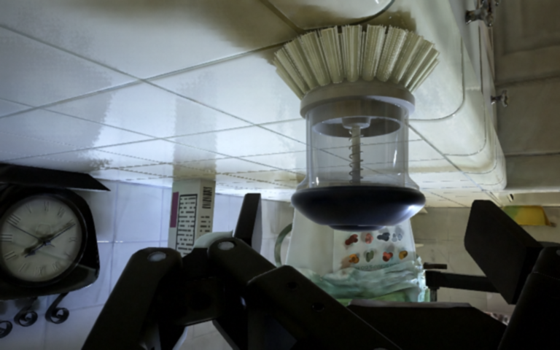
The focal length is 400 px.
The depth of the black clock located at column 70, row 262 is 632 mm.
The depth of pixel column 545, row 259 is 110 mm.
From the camera's viewpoint, the farther of pixel column 509, row 291 and pixel column 159, row 151 is pixel column 159, row 151.
Pixel column 117, row 140 is at a depth of 392 mm.
Pixel column 351, row 239 lies at roughly 638 mm from the camera.
In camera coordinates, pixel column 220, row 164 has a depth of 531 mm.
